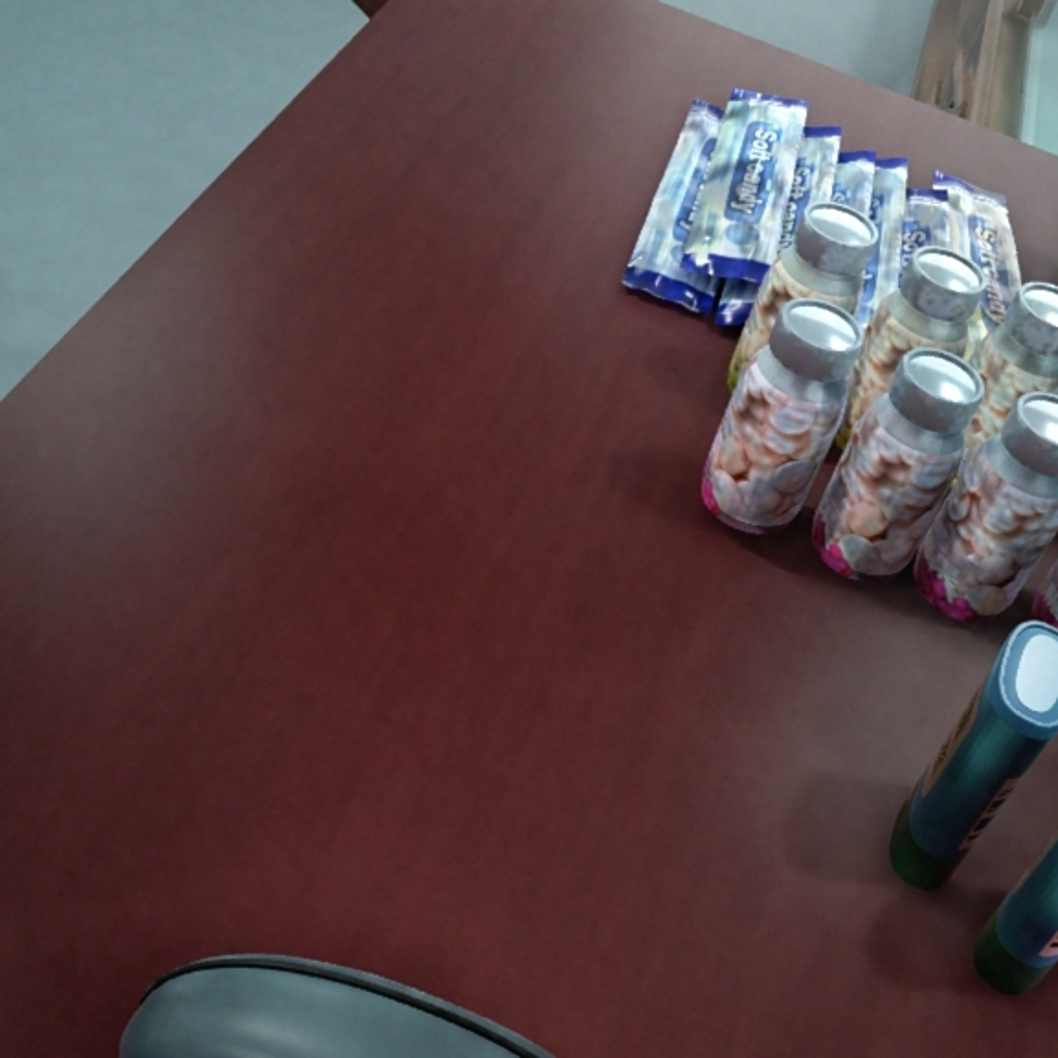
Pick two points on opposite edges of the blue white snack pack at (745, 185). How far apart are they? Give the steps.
Physical span ≈ 3.8 cm
Edges: (707, 178), (789, 195)
Apparent span = √((789 - 707)² + (195 - 178)²) = 84 px
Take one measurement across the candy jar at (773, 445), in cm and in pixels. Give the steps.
Physical span ≈ 3.6 cm
Edges: (722, 423), (820, 465)
Apparent span = √((820 - 722)² + (465 - 423)²) = 107 px
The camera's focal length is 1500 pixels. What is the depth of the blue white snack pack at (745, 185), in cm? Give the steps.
Distance = focal length × physical span / apparent span = 1500 × 3.8 / 84 = 67.9 cm
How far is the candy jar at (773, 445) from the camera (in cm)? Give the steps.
Distance = focal length × physical span / apparent span = 1500 × 3.6 / 107 = 50.5 cm
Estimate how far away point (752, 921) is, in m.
0.410
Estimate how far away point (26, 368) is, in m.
1.553
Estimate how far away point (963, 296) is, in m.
0.520
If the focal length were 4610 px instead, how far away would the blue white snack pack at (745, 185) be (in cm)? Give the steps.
Distance = focal length × physical span / apparent span = 4610 × 3.8 / 84 = 208.5 cm
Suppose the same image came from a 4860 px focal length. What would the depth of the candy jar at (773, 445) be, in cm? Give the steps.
Distance = focal length × physical span / apparent span = 4860 × 3.6 / 107 = 163.5 cm
